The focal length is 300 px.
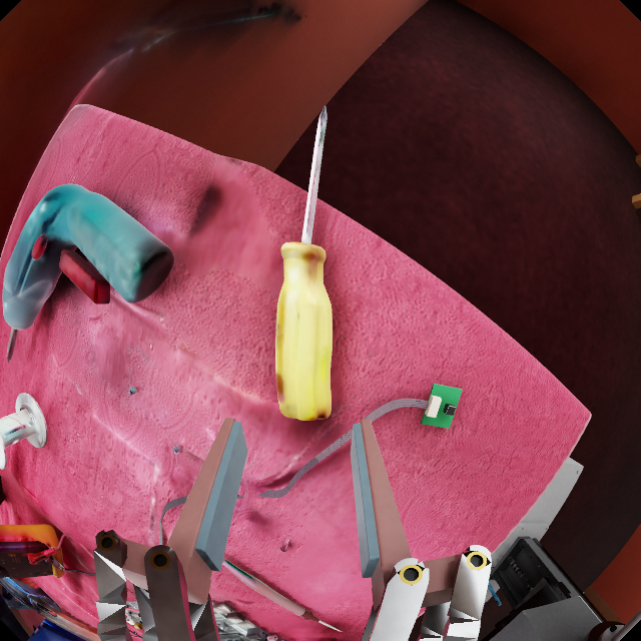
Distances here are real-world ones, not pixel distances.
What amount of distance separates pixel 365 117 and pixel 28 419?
114.1cm

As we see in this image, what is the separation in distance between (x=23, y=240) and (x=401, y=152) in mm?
1030

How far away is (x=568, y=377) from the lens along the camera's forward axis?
0.923 metres

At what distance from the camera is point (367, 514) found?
7.8 cm

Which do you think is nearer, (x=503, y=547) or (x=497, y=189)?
(x=503, y=547)

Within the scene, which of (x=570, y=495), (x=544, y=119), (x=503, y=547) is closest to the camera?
(x=503, y=547)

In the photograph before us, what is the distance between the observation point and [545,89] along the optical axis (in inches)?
33.43

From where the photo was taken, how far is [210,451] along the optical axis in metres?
0.100

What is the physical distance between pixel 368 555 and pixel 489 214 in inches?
43.15

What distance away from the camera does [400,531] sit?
70mm

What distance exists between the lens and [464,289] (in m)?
0.909

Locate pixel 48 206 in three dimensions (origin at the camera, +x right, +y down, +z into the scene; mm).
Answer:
(-169, -70, 124)

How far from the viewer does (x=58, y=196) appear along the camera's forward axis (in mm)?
126

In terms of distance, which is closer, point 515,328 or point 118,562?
point 118,562

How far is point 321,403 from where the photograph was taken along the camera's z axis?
148 millimetres

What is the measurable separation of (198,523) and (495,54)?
1.735 m

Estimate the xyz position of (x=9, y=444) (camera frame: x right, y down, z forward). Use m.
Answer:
(-0.254, 0.101, 0.136)
